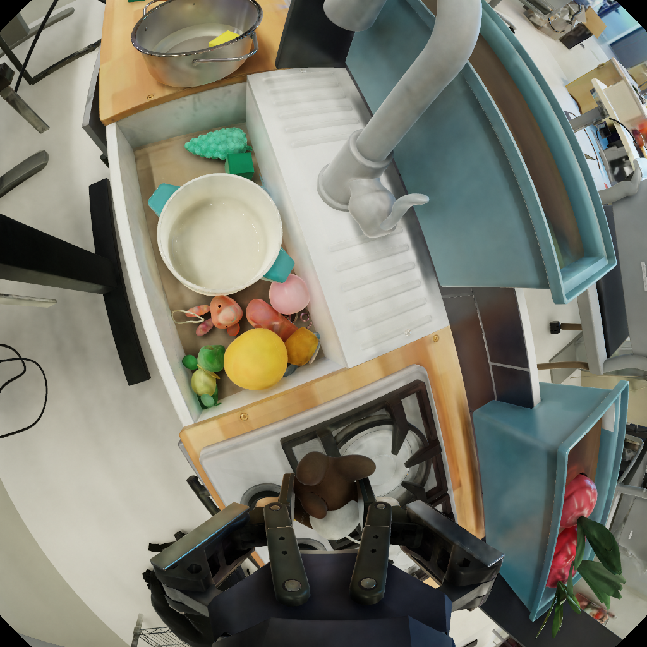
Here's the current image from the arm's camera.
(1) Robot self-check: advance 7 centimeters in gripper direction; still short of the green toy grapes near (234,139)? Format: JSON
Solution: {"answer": true}
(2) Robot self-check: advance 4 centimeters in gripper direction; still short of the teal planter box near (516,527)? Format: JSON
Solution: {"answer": false}
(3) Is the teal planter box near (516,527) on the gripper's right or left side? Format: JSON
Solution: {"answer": "right"}
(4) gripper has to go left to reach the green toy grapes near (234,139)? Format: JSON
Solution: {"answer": true}
